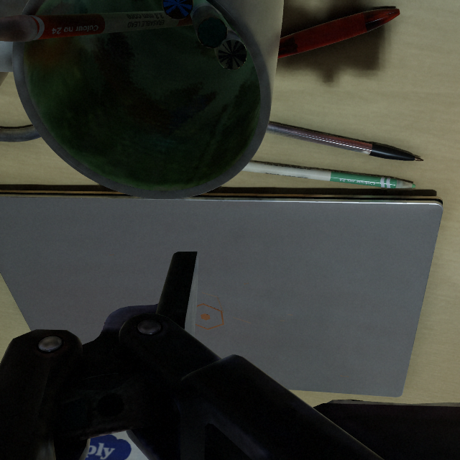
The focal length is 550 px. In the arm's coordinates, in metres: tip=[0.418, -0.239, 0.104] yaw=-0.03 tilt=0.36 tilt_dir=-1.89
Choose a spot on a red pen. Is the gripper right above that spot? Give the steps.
Red pen: at (353, 24)
Going straight down, the gripper lands at: (335, 37)
Gap right in the picture: about 0.009 m
Gap up in the picture: about 0.007 m
Picture right, in the arm's axes = (cos(yaw), sin(yaw)) = (cos(-0.03), sin(-0.03)) = (1.000, -0.030)
Picture up, in the arm's axes = (-sin(yaw), cos(yaw)) = (0.030, 1.000)
Move = gap right * picture right + gap up * picture up = 0.009 * (1.000, -0.030) + 0.007 * (0.030, 1.000) = (0.009, 0.007) m
New position = tip + move = (0.418, -0.239) + (0.009, 0.007) = (0.427, -0.232) m
Length of the move = sqrt(0.009^2 + 0.007^2) = 0.011 m
Lined up (within 0.02 m)? 0.011 < 0.02, so yes
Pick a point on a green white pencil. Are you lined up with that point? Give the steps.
Green white pencil: at (283, 172)
Going straight down, the gripper lands at: (335, 37)
Gap right in the picture: about -0.020 m
Gap up in the picture: about -0.097 m
Picture right, in the arm's axes = (cos(yaw), sin(yaw)) = (cos(-0.03), sin(-0.03)) = (1.000, -0.030)
Picture up, in the arm's axes = (-sin(yaw), cos(yaw)) = (0.030, 1.000)
Move = gap right * picture right + gap up * picture up = -0.020 * (1.000, -0.030) + (-0.097) * (0.030, 1.000) = (-0.023, -0.096) m
New position = tip + move = (0.418, -0.239) + (-0.023, -0.096) = (0.395, -0.335) m
Length of the move = sqrt((-0.023)^2 + (-0.096)^2) = 0.099 m
Lined up (within 0.02 m)? 0.099 >= 0.02, so no
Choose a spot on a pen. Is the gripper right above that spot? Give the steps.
Pen: at (295, 134)
Going straight down, the gripper lands at: (335, 37)
Gap right in the picture: about -0.015 m
Gap up in the picture: about -0.066 m
Picture right, in the arm's axes = (cos(yaw), sin(yaw)) = (cos(-0.03), sin(-0.03)) = (1.000, -0.030)
Picture up, in the arm's axes = (-sin(yaw), cos(yaw)) = (0.030, 1.000)
Move = gap right * picture right + gap up * picture up = -0.015 * (1.000, -0.030) + (-0.066) * (0.030, 1.000) = (-0.017, -0.066) m
New position = tip + move = (0.418, -0.239) + (-0.017, -0.066) = (0.401, -0.305) m
Length of the move = sqrt((-0.017)^2 + (-0.066)^2) = 0.068 m
Lined up (within 0.02 m)? 0.068 >= 0.02, so no
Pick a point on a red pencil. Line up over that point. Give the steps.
Red pencil: at (31, 25)
Going straight down, the gripper lands at: (335, 37)
Gap right in the picture: about -0.096 m
Gap up in the picture: about 0.057 m
Picture right, in the arm's axes = (cos(yaw), sin(yaw)) = (cos(-0.03), sin(-0.03)) = (1.000, -0.030)
Picture up, in the arm's axes = (-sin(yaw), cos(yaw)) = (0.030, 1.000)
Move = gap right * picture right + gap up * picture up = -0.096 * (1.000, -0.030) + 0.057 * (0.030, 1.000) = (-0.094, 0.060) m
New position = tip + move = (0.418, -0.239) + (-0.094, 0.060) = (0.324, -0.179) m
Length of the move = sqrt((-0.094)^2 + 0.060^2) = 0.112 m
Lined up already (within 0.02 m)? 0.112 >= 0.02, so no
